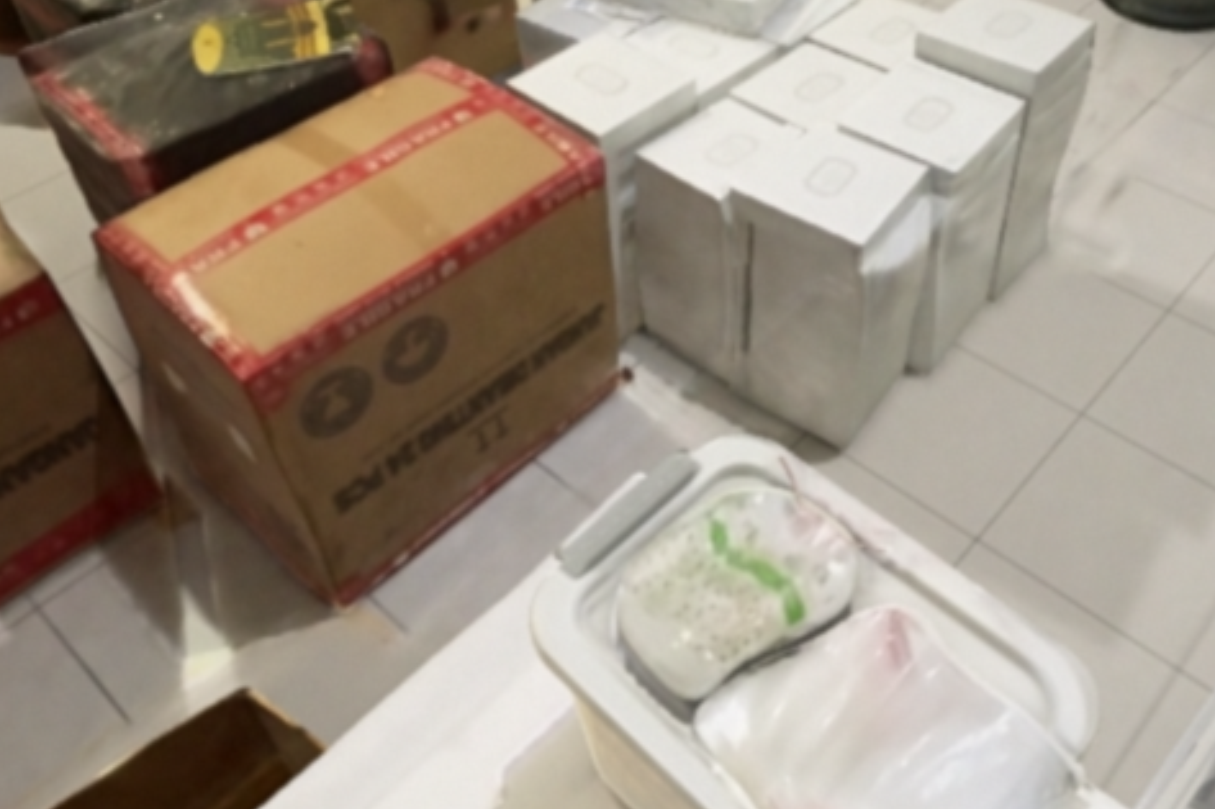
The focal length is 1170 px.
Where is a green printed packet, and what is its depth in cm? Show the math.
Pixel: (753, 548)
Opposite edges: (630, 652), (832, 518)
Size in pixels = sqrt((832 - 630)**2 + (652 - 518)**2) = 242 px
Real size ~ 11.9 cm
Distance from the camera = focal length * real size / size in pixels = 1170 * 11.9 / 242 = 57.5 cm
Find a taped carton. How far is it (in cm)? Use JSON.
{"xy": [368, 350], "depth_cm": 137.8}
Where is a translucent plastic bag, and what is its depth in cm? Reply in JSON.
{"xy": [908, 769], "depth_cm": 47.8}
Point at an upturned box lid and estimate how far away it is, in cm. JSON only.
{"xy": [751, 11], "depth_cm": 186.2}
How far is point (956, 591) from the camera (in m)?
0.56
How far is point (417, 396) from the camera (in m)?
1.48
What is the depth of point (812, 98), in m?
1.77
